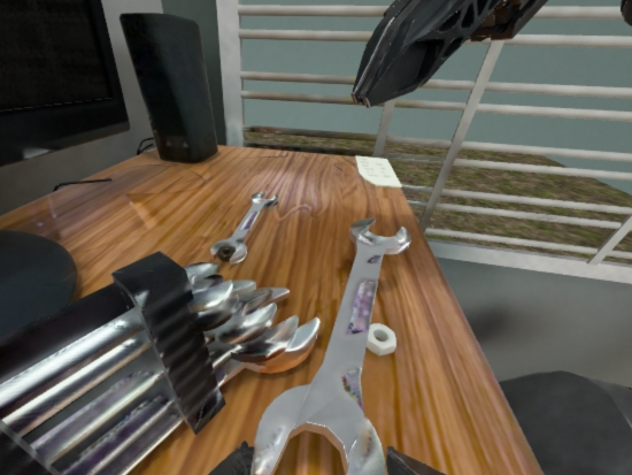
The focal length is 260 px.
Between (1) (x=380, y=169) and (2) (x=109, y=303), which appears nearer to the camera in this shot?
(2) (x=109, y=303)

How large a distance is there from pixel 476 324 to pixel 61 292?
85.2cm

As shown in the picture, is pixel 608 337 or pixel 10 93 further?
pixel 608 337

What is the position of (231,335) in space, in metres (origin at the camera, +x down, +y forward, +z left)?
(0.040, 0.097, 0.036)

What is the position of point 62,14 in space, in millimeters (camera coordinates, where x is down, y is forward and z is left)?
(-173, 180, 204)

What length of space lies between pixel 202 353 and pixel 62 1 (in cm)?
29.0

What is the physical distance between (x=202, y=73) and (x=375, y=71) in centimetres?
32.0

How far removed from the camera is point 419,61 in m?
0.134

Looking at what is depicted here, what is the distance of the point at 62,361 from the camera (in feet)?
0.182

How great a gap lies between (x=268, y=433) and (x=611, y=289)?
863mm

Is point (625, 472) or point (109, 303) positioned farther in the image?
point (625, 472)

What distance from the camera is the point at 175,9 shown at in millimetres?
424

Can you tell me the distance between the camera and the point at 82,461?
6.7 cm

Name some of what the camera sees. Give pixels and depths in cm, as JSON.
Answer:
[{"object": "white flat block", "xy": [370, 173], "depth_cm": 39.3}, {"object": "black speaker", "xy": [166, 41], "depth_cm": 27.8}, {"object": "white nut", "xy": [388, 336], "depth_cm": 14.6}]

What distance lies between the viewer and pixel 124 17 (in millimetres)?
265

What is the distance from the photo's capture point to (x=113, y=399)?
7.0 cm

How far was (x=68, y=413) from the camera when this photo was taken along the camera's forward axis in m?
0.064

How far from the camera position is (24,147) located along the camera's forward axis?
157mm
